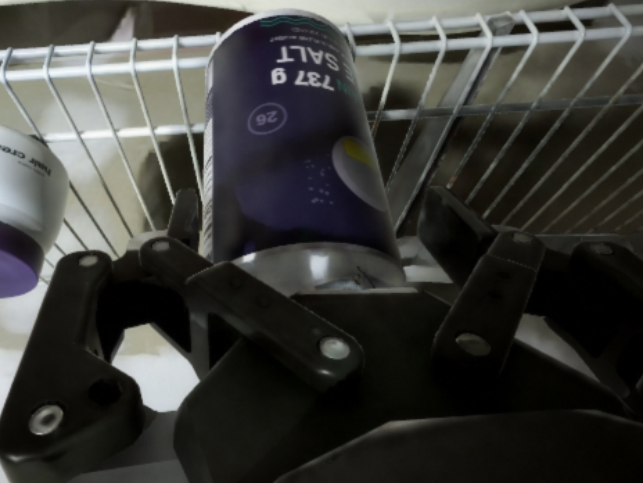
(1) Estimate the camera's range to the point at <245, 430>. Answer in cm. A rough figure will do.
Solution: 7 centimeters
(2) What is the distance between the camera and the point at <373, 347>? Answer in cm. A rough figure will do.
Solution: 9 centimeters
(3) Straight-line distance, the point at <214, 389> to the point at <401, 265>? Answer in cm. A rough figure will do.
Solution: 11 centimeters
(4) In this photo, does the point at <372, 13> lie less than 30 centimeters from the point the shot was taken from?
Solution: no
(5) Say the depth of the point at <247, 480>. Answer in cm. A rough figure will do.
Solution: 6 centimeters
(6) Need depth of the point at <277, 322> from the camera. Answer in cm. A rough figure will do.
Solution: 8 centimeters
